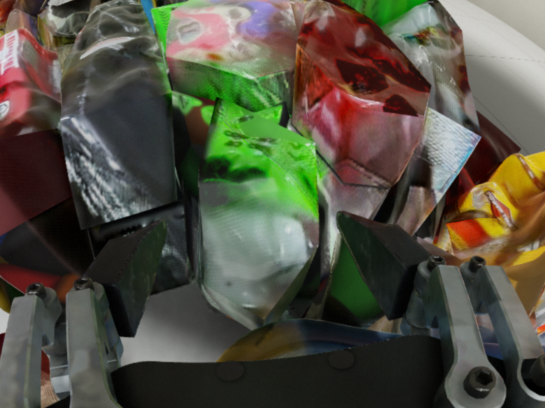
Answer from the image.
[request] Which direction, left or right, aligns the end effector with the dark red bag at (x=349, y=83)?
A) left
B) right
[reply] B)
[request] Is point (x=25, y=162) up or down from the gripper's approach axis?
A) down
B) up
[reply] B)
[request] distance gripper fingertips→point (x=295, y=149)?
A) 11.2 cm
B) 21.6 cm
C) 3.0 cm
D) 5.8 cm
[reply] D)
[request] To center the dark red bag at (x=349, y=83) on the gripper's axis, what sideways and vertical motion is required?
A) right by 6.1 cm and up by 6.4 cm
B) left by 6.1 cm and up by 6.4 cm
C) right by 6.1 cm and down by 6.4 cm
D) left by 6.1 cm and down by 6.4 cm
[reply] A)
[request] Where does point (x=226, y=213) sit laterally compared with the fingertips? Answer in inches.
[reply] Left by 0.5 in
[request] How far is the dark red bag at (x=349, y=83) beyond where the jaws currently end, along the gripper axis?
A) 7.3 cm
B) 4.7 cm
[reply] B)
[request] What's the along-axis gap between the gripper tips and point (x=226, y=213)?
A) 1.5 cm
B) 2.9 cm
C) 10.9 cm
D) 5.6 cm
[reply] A)
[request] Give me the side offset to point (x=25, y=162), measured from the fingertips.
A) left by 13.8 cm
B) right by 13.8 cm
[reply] A)
